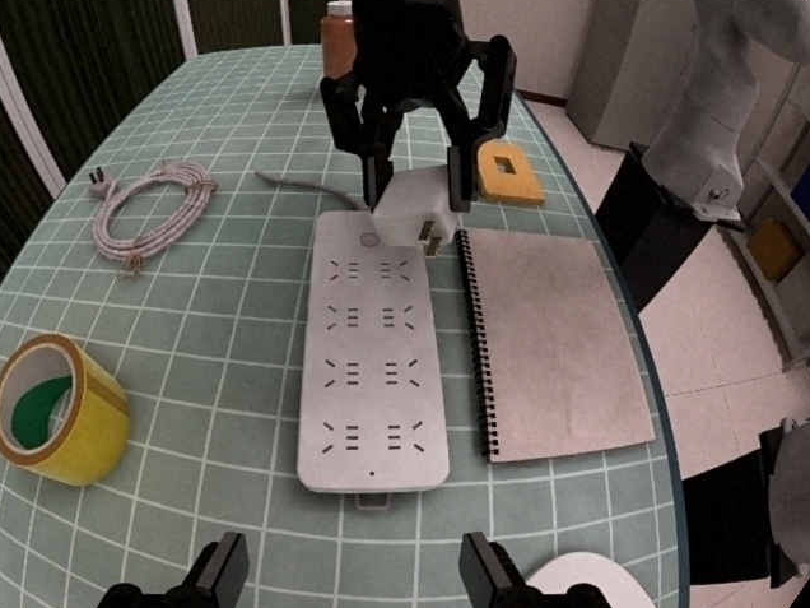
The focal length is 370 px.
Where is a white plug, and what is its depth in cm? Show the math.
Location: (406, 199)
Edge pixels: (383, 194), (458, 217)
Apparent size = sqrt((458 - 383)^2 + (217 - 194)^2) = 78 px
Actual size: about 4.8 cm
Depth = focal length * actual size / apparent size = 370 * 4.8 / 78 = 22.8 cm
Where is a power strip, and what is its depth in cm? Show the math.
Location: (390, 393)
Edge pixels: (303, 359), (437, 359)
Apparent size = 437 - 303 = 134 px
Actual size: about 8.8 cm
Depth = focal length * actual size / apparent size = 370 * 8.8 / 134 = 24.3 cm
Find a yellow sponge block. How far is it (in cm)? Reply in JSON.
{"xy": [506, 191], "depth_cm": 37.0}
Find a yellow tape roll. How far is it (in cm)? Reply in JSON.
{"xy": [22, 384], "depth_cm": 19.7}
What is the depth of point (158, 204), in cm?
37.9
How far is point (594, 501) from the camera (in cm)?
19.4
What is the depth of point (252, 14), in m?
1.09
